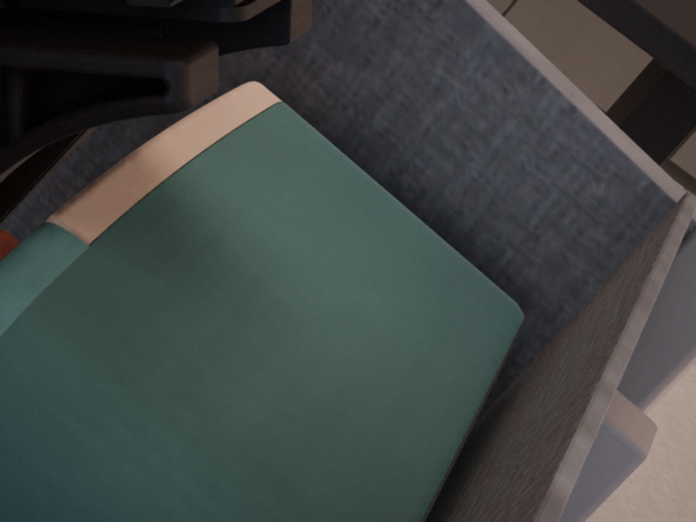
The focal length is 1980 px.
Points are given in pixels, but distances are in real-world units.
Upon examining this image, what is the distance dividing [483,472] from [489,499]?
0.051 metres

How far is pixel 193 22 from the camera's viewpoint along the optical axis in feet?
1.459

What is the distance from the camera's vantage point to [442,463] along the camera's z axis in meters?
0.443

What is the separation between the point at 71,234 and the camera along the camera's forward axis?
41.4 cm

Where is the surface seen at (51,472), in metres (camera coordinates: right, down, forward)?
(-0.055, 0.039, 0.368)

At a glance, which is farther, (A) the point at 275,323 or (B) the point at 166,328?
(A) the point at 275,323

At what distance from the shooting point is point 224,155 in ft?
1.616

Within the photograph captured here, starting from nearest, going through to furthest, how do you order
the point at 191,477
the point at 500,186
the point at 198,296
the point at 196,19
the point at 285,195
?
the point at 191,477
the point at 196,19
the point at 198,296
the point at 285,195
the point at 500,186

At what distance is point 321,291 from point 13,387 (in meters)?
0.114

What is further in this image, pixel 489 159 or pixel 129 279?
pixel 489 159

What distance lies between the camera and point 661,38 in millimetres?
1601

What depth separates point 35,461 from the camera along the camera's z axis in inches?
14.48

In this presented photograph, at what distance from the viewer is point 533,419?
1.495 ft

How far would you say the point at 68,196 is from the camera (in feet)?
2.097

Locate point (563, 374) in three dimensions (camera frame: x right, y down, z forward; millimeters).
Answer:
(51, 27, 471)

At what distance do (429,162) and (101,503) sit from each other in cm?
23.7

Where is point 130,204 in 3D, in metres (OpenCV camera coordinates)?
(-0.048, -0.012, 0.440)

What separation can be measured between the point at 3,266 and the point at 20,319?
1.6cm

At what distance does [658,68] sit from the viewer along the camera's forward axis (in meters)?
2.001

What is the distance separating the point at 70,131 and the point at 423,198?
0.704 ft

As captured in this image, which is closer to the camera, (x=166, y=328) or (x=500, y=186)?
(x=166, y=328)

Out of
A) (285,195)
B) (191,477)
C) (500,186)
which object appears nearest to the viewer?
(191,477)

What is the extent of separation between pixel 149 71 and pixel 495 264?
8.78 inches
